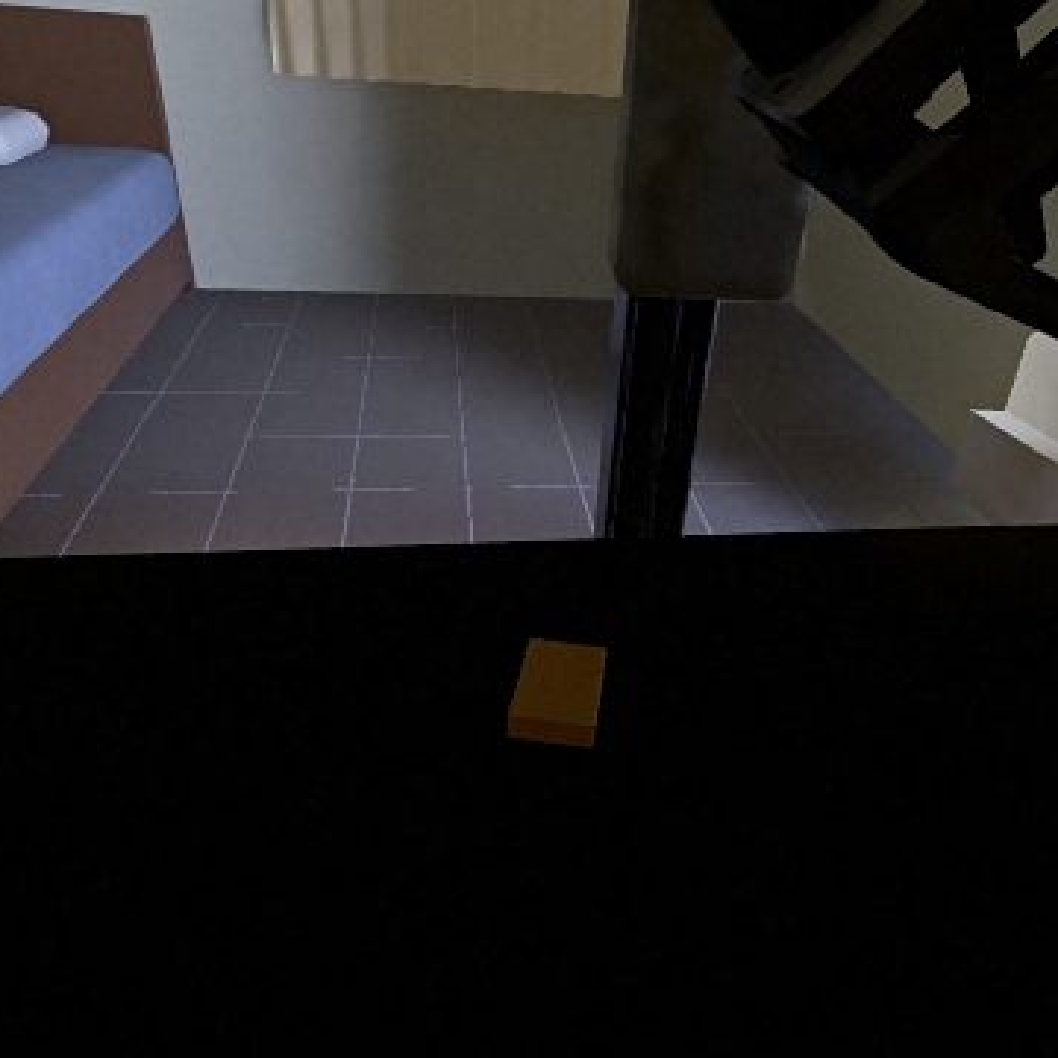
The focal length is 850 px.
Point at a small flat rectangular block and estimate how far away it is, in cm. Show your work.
Pixel: (565, 680)
Edges: (517, 686), (599, 698)
Apparent size = sqrt((599 - 517)^2 + (698 - 686)^2) = 83 px
Real size: about 3.4 cm
Distance = focal length * real size / apparent size = 850 * 3.4 / 83 = 34.8 cm
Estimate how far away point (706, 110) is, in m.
0.688
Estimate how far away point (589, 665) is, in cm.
36.1
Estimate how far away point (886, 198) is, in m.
0.148
